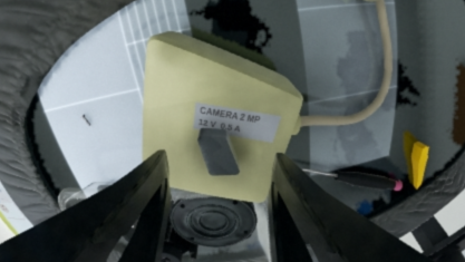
In my own camera frame, to point at the screwdriver located at <377, 184> I have to go down.
Lining the jaws up with the spot at <347, 201> requires a translation of 12.7 centimeters right and 11.3 centimeters down.
In the gripper's forward direction, the gap from the tips to the yellow tapered holder located at <417, 156> measures 5.6 centimeters.
In the pointing direction, the distance still to close between the jaws and the screwdriver located at <377, 184> is 5.0 centimeters.
In its own frame, the gripper should go toward the yellow tapered holder located at <417, 156> by 18.8 centimeters right and 5.6 centimeters down.
The forward distance from the fingertips along the gripper's axis to the spot at <114, 158> is 6.8 centimeters.
The arm's lateral step to align the jaws with the screwdriver located at <377, 184> is 14.5 centimeters right.
Ignoring sideways offset, the spot at <347, 201> is ahead of the fingertips along the gripper's axis by 5.9 centimeters.
